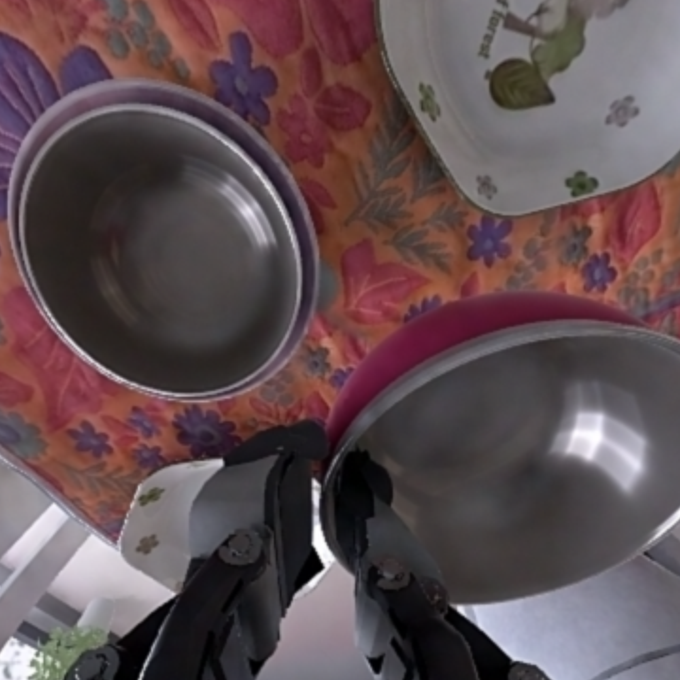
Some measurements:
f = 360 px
the bowl at <138, 261> range from camera ... 22.3 centimeters
measured depth of the point at <386, 295> ... 27.4 centimeters
the point at <161, 599> camera range ... 129.9 centimeters
the point at <59, 267> distance to camera ... 18.7 centimeters
